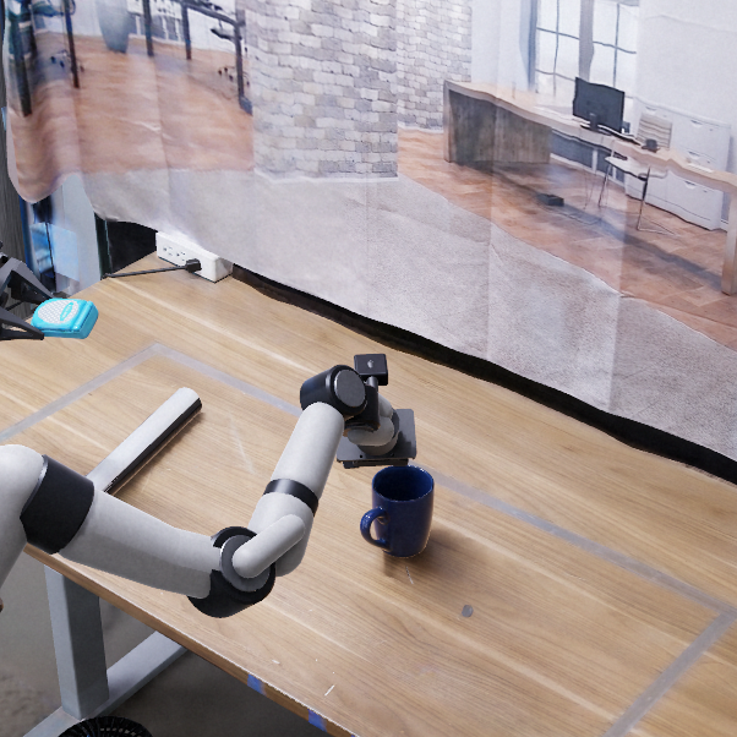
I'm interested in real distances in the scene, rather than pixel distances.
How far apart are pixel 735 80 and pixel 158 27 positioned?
1.027m

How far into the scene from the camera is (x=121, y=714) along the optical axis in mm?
3460

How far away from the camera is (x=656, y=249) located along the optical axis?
8.126 ft

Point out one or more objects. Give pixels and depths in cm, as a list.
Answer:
- white power outlet box (180,251): 310.9 cm
- long white roll (146,443): 263.8 cm
- turquoise case (50,312): 241.3 cm
- dark blue cup (411,491): 250.2 cm

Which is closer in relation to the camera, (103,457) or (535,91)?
(535,91)

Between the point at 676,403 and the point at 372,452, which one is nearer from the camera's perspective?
the point at 372,452

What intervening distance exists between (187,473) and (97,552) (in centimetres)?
75.4

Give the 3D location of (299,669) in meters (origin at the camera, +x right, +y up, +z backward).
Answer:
(-0.087, -0.377, -2.301)

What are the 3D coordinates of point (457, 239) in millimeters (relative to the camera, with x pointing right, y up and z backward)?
(131, 190, -2702)

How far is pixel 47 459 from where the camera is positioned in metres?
1.880

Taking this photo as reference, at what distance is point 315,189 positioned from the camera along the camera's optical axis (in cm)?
285.1

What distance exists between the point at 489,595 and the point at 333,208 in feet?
2.378

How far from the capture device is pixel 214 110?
114.99 inches

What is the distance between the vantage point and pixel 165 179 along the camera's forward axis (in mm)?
3062

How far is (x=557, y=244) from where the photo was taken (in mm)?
2584

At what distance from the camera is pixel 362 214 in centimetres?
279.8

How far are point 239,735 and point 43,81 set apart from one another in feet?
4.087

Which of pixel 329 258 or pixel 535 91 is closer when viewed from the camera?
pixel 535 91
